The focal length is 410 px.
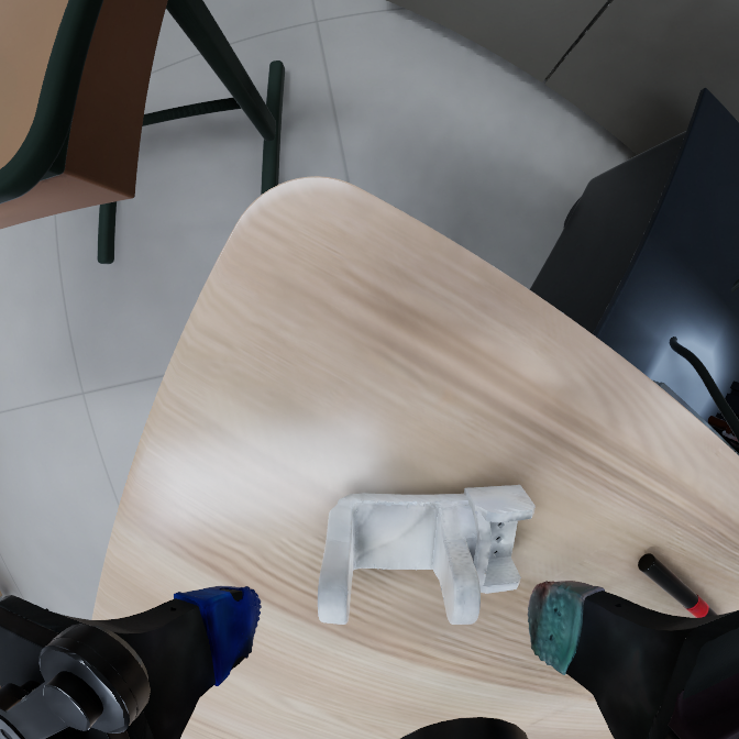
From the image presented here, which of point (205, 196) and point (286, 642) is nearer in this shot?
point (286, 642)

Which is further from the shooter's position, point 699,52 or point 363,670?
point 699,52

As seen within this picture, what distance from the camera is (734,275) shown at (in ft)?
1.21

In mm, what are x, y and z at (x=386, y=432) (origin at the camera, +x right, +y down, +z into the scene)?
(7, 27, 175)

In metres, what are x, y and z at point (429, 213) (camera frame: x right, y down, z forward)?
(0.128, -0.335, 0.842)

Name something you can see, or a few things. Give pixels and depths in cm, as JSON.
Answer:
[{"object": "black rod", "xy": [648, 565], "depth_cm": 17.5}]

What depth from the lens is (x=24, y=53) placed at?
135 mm

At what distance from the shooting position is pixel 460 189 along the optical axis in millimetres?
831

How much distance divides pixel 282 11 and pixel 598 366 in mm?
1126

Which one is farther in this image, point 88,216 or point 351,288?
point 88,216

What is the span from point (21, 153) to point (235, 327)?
16.7cm

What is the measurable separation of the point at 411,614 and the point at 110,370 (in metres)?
1.00

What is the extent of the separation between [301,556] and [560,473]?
0.13m

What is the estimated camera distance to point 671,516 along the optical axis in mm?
181

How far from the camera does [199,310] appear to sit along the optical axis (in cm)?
16.8

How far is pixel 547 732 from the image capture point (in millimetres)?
216

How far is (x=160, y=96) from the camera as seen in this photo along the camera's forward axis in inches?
31.37

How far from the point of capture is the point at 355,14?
0.76 m
